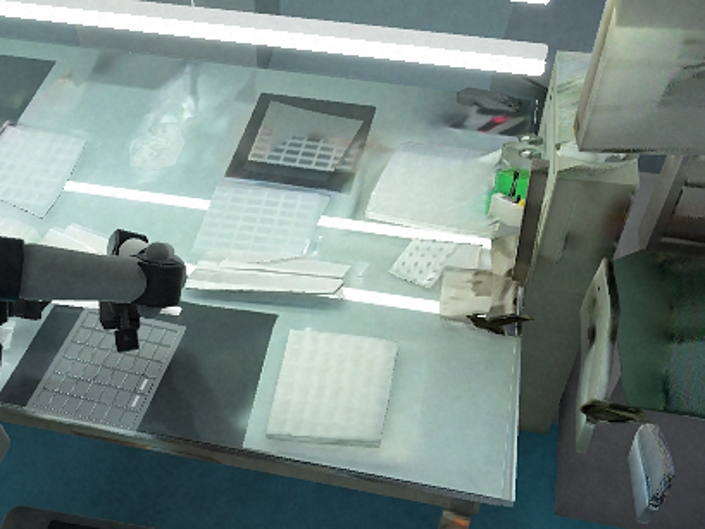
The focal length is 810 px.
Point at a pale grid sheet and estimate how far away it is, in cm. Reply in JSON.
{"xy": [271, 233], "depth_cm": 189.6}
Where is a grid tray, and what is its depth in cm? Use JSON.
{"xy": [83, 393], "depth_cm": 162.3}
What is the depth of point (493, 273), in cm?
179.9
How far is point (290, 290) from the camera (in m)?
1.770
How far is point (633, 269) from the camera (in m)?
1.825
